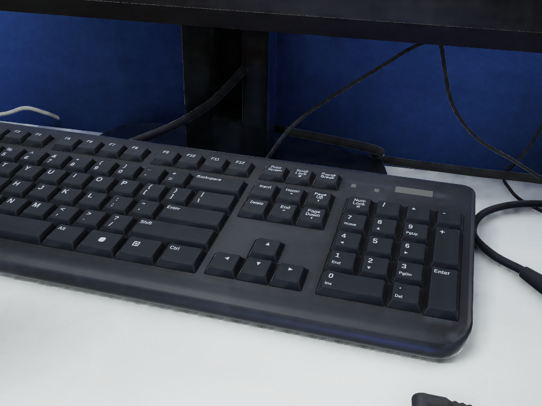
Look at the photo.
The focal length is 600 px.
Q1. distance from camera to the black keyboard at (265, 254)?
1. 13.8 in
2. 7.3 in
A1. 1

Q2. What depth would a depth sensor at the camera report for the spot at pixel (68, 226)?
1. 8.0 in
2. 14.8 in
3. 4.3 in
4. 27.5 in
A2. 2

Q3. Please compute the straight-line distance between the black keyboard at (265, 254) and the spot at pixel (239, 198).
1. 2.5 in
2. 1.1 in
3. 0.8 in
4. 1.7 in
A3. 1

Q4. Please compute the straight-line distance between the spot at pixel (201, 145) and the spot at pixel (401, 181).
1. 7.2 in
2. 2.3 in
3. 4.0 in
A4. 1

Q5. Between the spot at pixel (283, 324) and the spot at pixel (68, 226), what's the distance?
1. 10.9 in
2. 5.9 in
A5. 2

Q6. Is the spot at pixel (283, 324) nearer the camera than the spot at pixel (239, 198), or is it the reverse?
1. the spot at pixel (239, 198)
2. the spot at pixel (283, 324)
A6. 2

